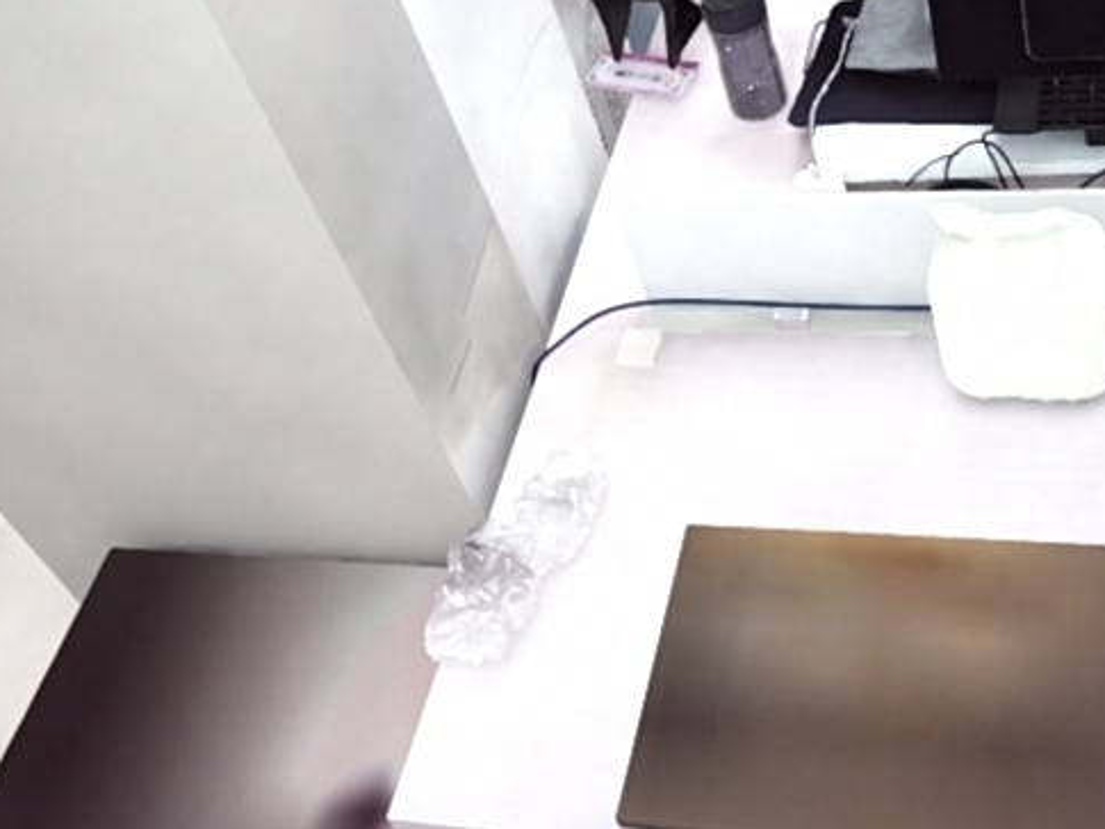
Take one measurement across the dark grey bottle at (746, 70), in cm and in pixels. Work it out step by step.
Physical size ≈ 7.0 cm
Edge pixels: (720, 78), (781, 62)
Size in the image = sqrt((781 - 720)^2 + (78 - 62)^2) = 63 px
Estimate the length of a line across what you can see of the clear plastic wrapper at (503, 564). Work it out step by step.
Physical size ≈ 24.7 cm
Edge pixels: (439, 660), (583, 446)
Size in the image = sqrt((583 - 439)^2 + (660 - 446)^2) = 258 px
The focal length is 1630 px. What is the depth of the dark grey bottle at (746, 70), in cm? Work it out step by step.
Distance = focal length * physical size / size in the image = 1630 * 7.0 / 63 = 181.1 cm
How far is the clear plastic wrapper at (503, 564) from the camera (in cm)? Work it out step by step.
Distance = focal length * physical size / size in the image = 1630 * 24.7 / 258 = 156.1 cm
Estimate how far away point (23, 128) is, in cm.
131.8
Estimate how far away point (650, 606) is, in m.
1.431
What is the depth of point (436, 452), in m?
1.532
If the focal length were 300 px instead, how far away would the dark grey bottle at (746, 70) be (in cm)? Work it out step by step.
Distance = focal length * physical size / size in the image = 300 * 7.0 / 63 = 33.3 cm
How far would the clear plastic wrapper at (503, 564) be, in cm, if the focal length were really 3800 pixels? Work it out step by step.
Distance = focal length * physical size / size in the image = 3800 * 24.7 / 258 = 363.8 cm
